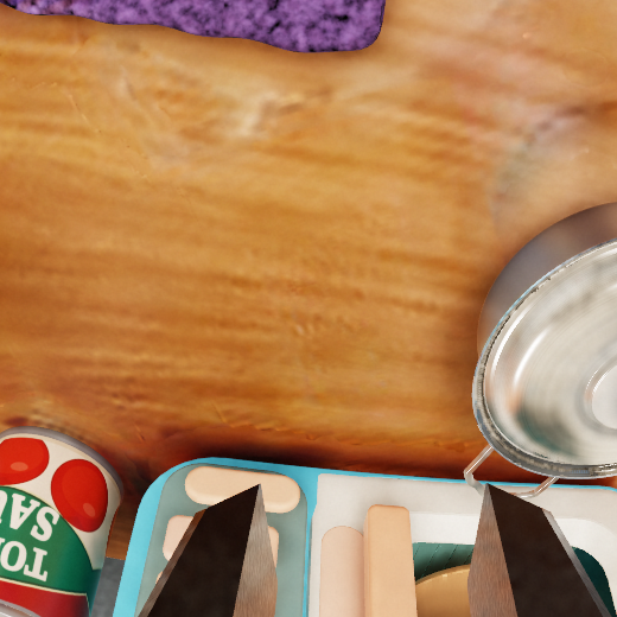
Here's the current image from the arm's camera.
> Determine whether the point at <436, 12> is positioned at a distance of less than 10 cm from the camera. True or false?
False
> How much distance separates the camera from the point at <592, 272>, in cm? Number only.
14.0
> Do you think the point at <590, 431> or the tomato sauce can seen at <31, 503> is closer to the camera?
point at <590, 431>
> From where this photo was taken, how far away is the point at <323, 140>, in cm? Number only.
15.7
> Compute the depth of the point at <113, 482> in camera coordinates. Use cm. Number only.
24.8
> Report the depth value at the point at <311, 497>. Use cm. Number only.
22.6
